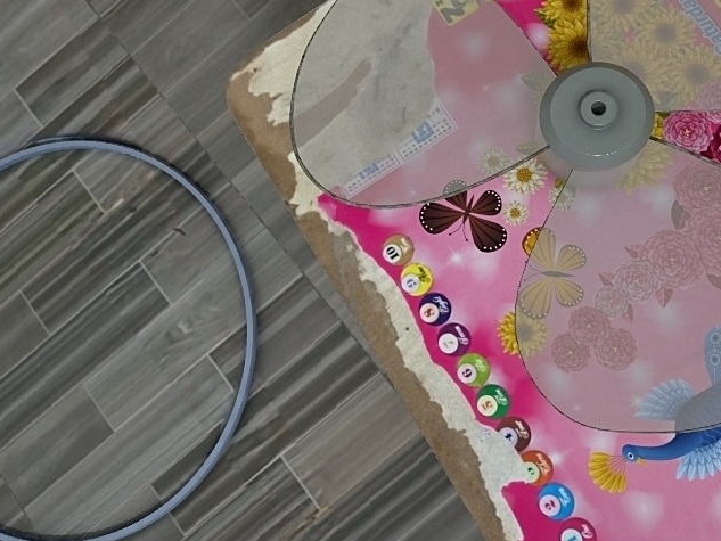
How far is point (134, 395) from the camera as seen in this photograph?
931 mm

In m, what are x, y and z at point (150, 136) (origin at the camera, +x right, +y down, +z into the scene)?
(-0.240, -0.154, 0.959)

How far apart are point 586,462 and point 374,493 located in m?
0.350

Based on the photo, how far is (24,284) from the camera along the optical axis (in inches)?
38.05

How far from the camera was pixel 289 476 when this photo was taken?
0.895 m

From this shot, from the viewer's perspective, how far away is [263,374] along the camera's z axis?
2.986ft

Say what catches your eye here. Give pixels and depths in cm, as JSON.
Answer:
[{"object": "grey fan blade", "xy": [613, 275], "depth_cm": 53.2}, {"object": "blue plastic hoop", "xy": [7, 162], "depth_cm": 97.3}]

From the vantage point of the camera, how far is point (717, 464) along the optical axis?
558 millimetres

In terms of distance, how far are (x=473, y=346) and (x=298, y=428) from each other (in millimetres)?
357

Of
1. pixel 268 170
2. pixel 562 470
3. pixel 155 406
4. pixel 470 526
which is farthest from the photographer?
pixel 155 406

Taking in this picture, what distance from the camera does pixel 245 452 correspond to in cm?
90.5

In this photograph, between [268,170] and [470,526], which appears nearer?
[268,170]

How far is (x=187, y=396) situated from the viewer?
92.1 cm

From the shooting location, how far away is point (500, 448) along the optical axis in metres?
0.580

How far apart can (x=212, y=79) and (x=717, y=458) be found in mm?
648

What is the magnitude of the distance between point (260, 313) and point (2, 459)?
33.2 cm

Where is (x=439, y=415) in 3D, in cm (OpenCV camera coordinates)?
(5.2, 9.6, 58.9)
